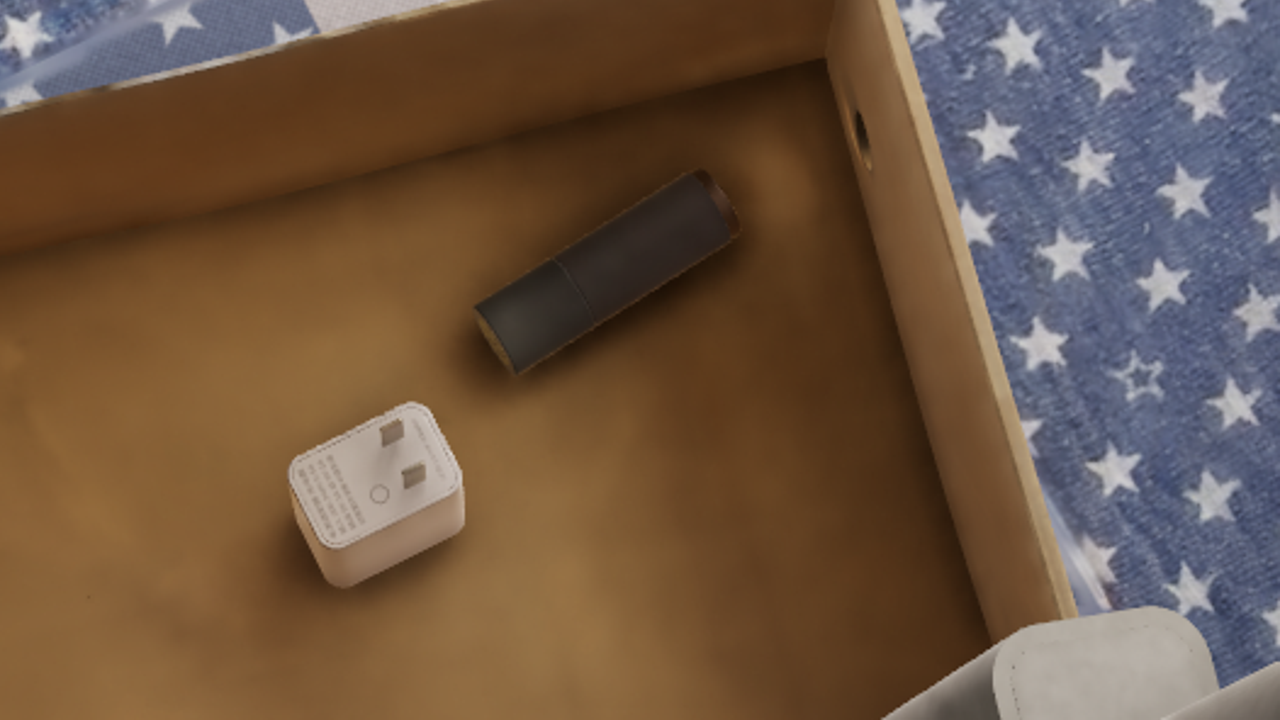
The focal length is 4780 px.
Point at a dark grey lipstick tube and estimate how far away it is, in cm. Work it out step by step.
Pixel: (638, 251)
Edges: (489, 344), (725, 197)
Size in pixels = √((725 - 489)² + (344 - 197)²) = 278 px
Physical size ≈ 7.3 cm
Depth = focal length · physical size / size in pixels = 4780 · 7.3 / 278 = 125.5 cm
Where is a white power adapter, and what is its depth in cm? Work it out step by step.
Pixel: (349, 502)
Edges: (302, 532), (452, 457)
Size in pixels = √((452 - 302)² + (532 - 457)²) = 168 px
Physical size ≈ 4.5 cm
Depth = focal length · physical size / size in pixels = 4780 · 4.5 / 168 = 128.0 cm
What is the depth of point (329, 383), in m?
1.266
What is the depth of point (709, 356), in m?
1.267
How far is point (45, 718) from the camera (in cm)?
123.9
